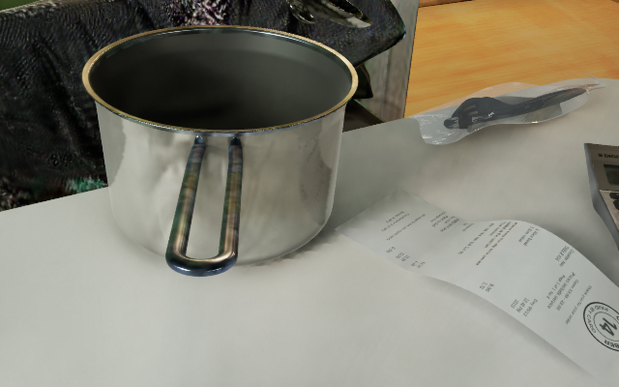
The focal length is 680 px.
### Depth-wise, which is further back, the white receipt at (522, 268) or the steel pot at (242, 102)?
The steel pot.

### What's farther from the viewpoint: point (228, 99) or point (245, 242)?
Point (228, 99).

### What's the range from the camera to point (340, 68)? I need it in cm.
46.1cm.

